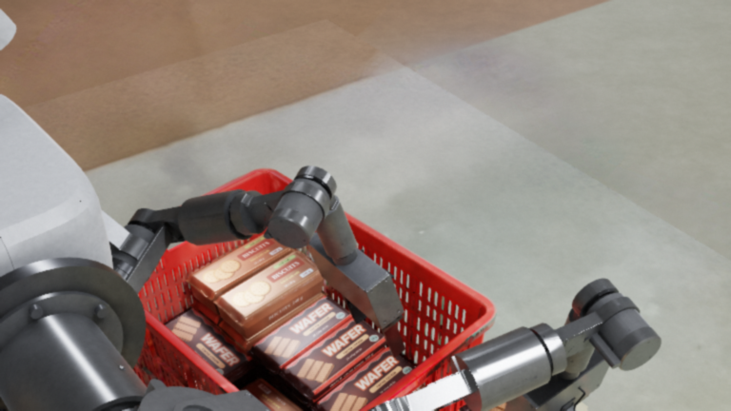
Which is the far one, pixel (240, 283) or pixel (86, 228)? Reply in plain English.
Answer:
Farther: pixel (240, 283)
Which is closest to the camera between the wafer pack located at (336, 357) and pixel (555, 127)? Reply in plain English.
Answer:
The wafer pack located at (336, 357).
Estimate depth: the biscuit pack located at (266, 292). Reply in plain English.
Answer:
Estimated at 164 cm.
